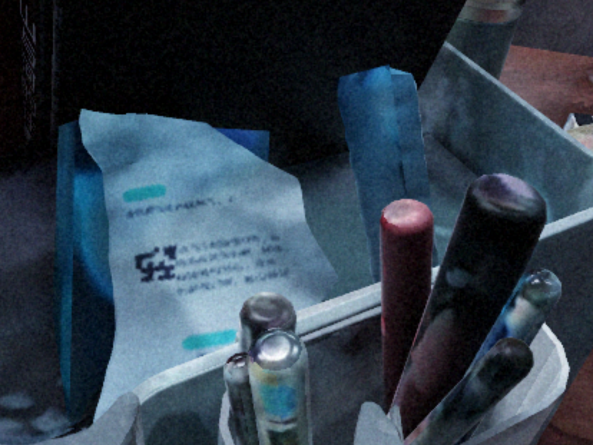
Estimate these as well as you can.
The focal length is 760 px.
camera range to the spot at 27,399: 0.22 m
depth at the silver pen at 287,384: 0.12 m
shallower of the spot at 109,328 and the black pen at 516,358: The black pen at 516,358
